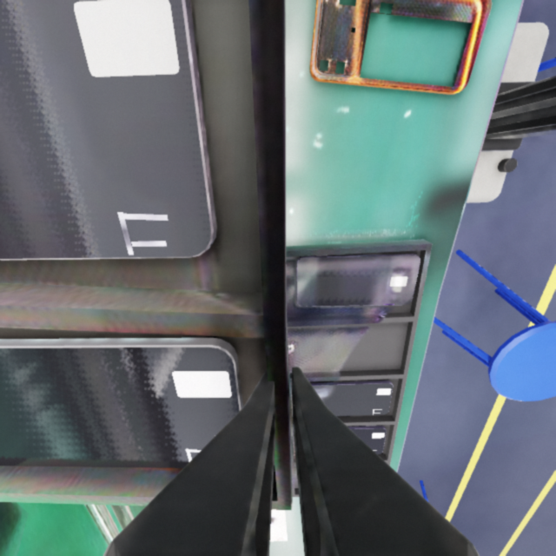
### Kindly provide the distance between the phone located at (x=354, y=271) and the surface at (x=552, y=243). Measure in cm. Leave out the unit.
134.7

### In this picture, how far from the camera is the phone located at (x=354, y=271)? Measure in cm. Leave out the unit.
34.8

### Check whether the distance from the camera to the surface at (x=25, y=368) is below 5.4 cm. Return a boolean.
False

